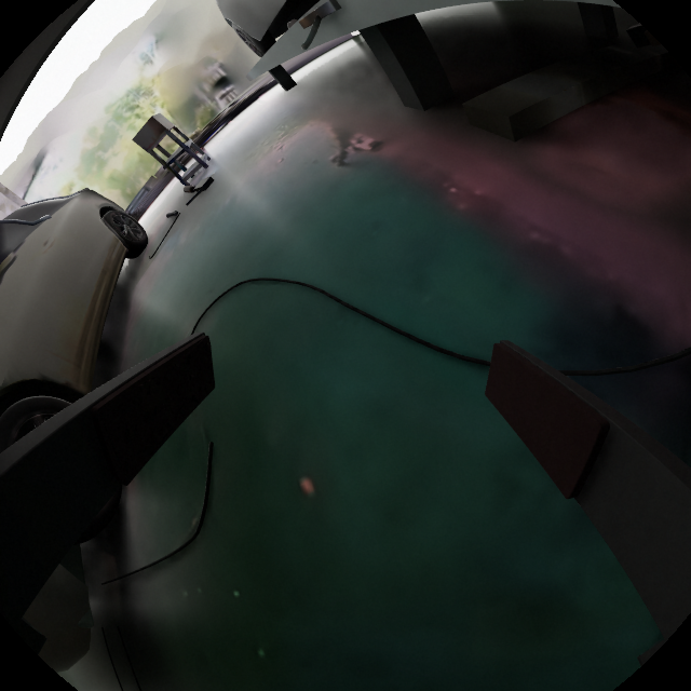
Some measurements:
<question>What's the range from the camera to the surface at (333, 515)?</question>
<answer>It's roughly 46.0 cm from the lens.</answer>
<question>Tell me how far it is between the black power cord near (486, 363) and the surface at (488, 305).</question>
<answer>Close to 11.2 cm.</answer>
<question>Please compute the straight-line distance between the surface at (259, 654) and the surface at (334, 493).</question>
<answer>approx 44.3 cm</answer>
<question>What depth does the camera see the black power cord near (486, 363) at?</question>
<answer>That's 42.2 cm.</answer>
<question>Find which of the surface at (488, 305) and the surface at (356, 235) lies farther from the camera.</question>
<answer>The farther one is the surface at (356, 235).</answer>
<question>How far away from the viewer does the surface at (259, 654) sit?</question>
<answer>37.5 cm.</answer>
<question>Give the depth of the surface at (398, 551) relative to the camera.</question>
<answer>The surface at (398, 551) sits about 37.9 cm away.</answer>
